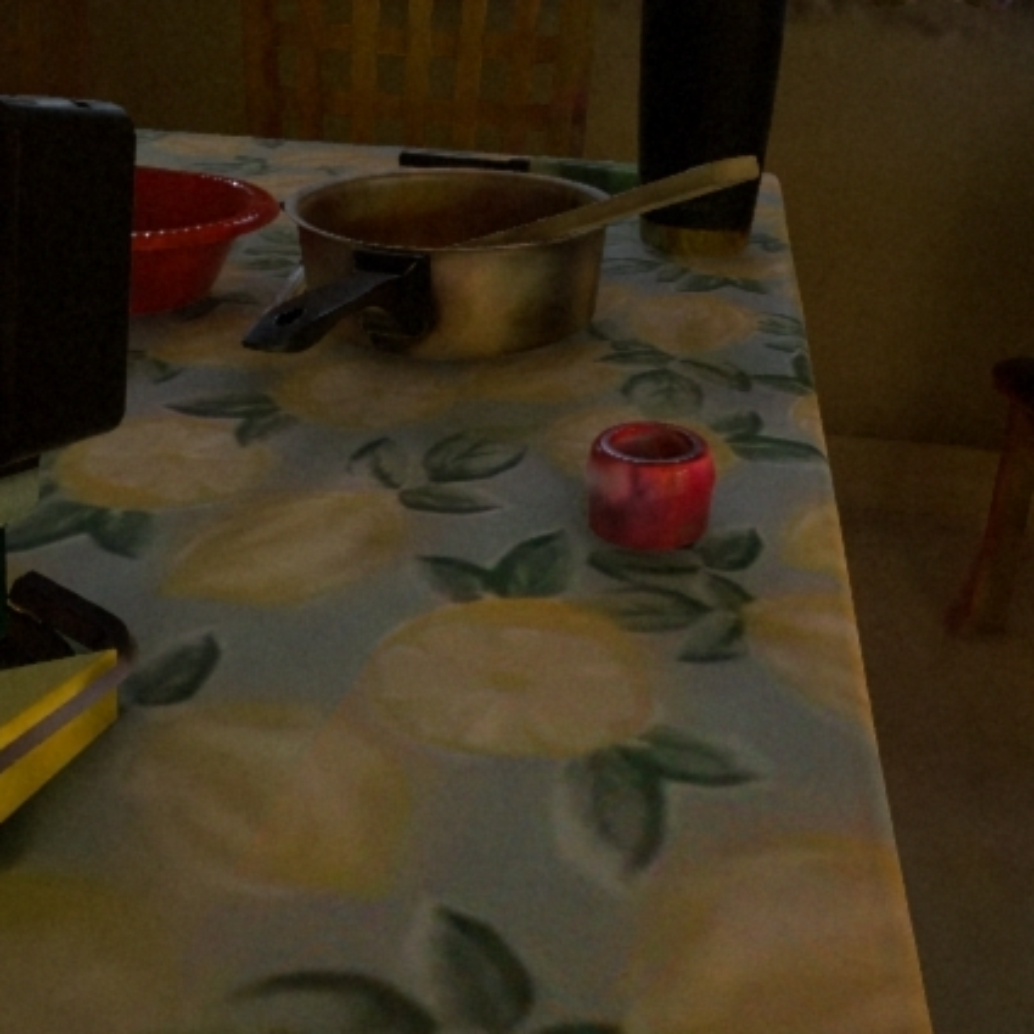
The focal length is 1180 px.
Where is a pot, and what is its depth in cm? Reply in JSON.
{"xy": [409, 278], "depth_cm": 51.6}
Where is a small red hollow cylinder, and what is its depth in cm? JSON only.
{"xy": [650, 499], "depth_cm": 38.6}
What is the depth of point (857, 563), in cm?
185.4
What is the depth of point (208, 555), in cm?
37.9
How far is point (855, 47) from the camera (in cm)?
176.0
